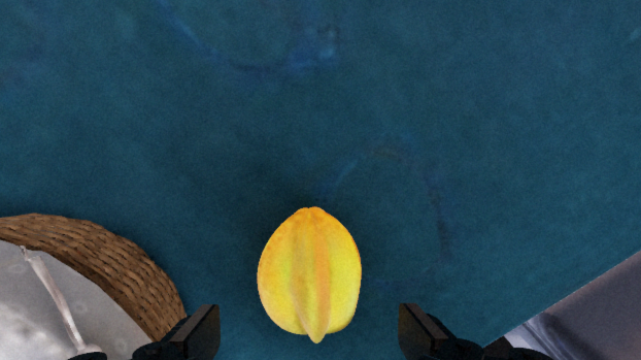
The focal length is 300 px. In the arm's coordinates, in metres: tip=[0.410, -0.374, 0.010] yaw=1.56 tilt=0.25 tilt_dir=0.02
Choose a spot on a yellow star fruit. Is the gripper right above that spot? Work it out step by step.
Yellow star fruit: pixel (326, 258)
Spot straight below the gripper: (309, 286)
Error right in the picture ≈ 0.011 m
Error up in the picture ≈ 0.010 m
Picture right, in the arm's axes = (cos(yaw), sin(yaw)) = (cos(1.56), sin(1.56)) = (0.011, 1.000)
Picture up, in the arm's axes = (-sin(yaw), cos(yaw)) = (-1.000, 0.011)
Move = error right × picture right + error up × picture up = 0.011 × (0.011, 1.000) + 0.010 × (-1.000, 0.011) = (-0.010, 0.011) m
Target = tip + move = (0.410, -0.374) + (-0.010, 0.011) = (0.400, -0.363) m
Distance to move = √((-0.010)² + 0.011²) = 0.015 m
Lined up (within 0.02 m)? 0.015 < 0.02, so yes
